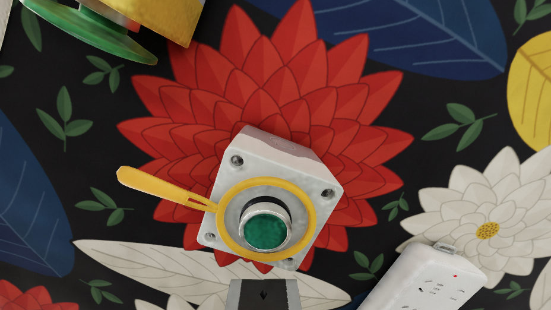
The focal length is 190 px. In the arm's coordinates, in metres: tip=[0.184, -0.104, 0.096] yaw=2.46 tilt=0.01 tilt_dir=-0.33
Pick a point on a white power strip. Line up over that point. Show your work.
White power strip: pixel (442, 273)
Spot straight below the gripper: (265, 237)
Offset right in the image ≈ 0.175 m
Offset up in the image ≈ -0.085 m
Image right, in the arm's axes = (cos(yaw), sin(yaw)) = (cos(2.46), sin(2.46)) = (-0.777, 0.630)
Image up, in the arm's axes = (-sin(yaw), cos(yaw)) = (-0.630, -0.777)
Move = offset right · image right + offset up · image up = 0.175 · (-0.777, 0.630) + (-0.085) · (-0.630, -0.777) = (-0.082, 0.176) m
Goal = tip + move = (0.184, -0.104) + (-0.082, 0.176) = (0.102, 0.072) m
Length of the move = √((-0.082)² + 0.176²) = 0.194 m
Lined up before the move (within 0.02 m)? 0.194 ≥ 0.02, so no
